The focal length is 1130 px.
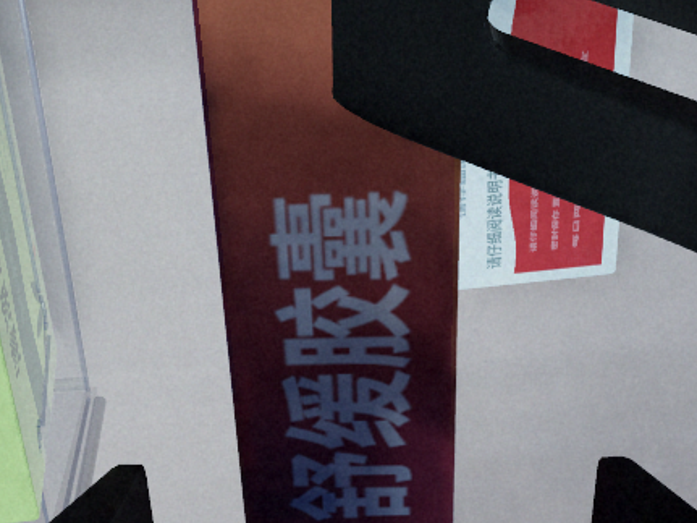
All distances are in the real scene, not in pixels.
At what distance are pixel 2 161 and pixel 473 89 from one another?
0.208 metres

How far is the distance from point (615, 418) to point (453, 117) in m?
0.310

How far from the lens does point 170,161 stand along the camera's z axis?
1.049ft

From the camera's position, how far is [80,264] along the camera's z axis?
1.091 ft

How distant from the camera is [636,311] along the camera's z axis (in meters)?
0.362

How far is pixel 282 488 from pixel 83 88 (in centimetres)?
21.8

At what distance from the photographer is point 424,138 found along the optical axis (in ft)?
0.298

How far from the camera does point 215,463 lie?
0.373 meters

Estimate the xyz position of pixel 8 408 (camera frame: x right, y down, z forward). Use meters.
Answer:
(-0.077, 0.033, 0.253)

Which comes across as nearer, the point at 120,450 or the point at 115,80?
the point at 115,80

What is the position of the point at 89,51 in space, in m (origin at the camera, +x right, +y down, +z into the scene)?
(-0.069, -0.056, 0.302)

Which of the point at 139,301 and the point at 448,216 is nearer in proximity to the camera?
the point at 448,216

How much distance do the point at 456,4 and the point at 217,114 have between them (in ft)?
0.068

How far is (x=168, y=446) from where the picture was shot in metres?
0.368

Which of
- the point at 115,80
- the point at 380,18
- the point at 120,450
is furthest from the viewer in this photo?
the point at 120,450

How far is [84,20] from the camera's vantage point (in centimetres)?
29.8

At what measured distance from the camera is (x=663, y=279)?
0.357 m
